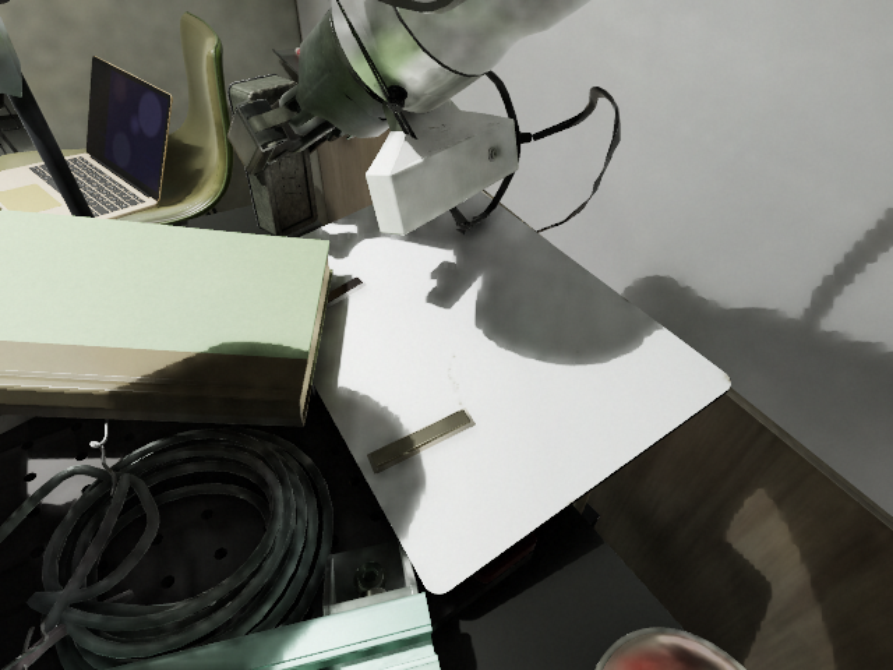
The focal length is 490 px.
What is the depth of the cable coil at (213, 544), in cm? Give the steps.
Physical size ≈ 13.3 cm
Opposite edges: (47, 544), (331, 544)
Size in pixels = 331 - 47 = 284 px
Depth = focal length × physical size / size in pixels = 490 × 13.3 / 284 = 22.9 cm
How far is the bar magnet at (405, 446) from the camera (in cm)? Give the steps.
Physical size ≈ 6.1 cm
Opposite edges: (370, 464), (471, 415)
Size in pixels = √((471 - 370)² + (464 - 415)²) = 112 px
Depth = focal length × physical size / size in pixels = 490 × 6.1 / 112 = 26.7 cm
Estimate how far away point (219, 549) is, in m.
0.256
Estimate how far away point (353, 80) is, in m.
0.284
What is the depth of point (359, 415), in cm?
29.2
